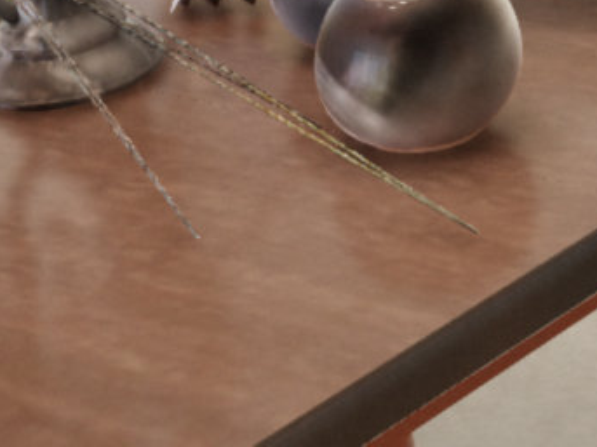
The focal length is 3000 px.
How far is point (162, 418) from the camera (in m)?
0.915
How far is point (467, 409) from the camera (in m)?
2.526
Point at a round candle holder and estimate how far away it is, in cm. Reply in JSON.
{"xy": [442, 39], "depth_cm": 105.6}
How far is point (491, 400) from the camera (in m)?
2.535
